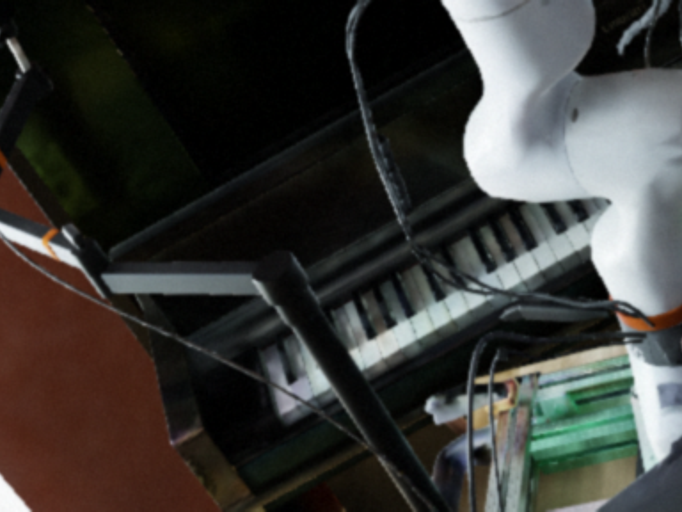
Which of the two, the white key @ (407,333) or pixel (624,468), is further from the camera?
white key @ (407,333)
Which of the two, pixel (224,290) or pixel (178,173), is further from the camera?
pixel (178,173)
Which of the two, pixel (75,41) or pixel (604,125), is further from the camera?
pixel (75,41)
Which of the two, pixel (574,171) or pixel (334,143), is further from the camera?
pixel (334,143)
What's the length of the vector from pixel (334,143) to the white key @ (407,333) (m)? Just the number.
0.25
